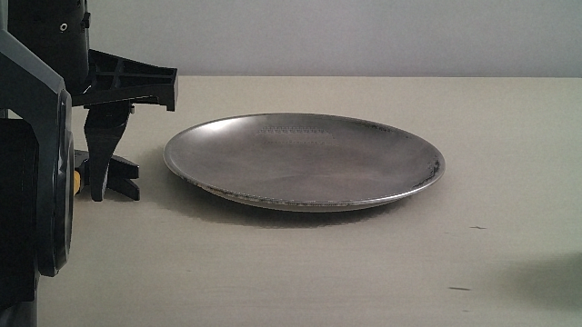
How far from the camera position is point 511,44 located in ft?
4.530

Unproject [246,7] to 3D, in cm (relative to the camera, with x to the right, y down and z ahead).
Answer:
(-3.9, -13.6, 133.9)

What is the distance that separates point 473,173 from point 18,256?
60.2cm

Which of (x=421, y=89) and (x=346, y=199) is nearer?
(x=346, y=199)

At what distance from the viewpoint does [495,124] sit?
1.249m

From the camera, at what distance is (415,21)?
1.362 m

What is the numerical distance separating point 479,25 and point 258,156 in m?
0.320

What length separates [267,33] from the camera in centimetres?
134.9

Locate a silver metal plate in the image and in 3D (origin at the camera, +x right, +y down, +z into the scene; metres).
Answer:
[345,163], at (0.040, 0.000, 1.137)

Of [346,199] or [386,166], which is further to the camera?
[386,166]

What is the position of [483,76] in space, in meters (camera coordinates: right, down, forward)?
(0.174, -0.079, 1.387)

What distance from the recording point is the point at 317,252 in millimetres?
973

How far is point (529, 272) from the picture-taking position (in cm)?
95.5

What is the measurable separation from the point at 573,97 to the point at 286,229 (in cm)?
42.2

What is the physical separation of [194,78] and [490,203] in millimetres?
367

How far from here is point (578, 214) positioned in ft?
3.467

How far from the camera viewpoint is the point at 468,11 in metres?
1.365
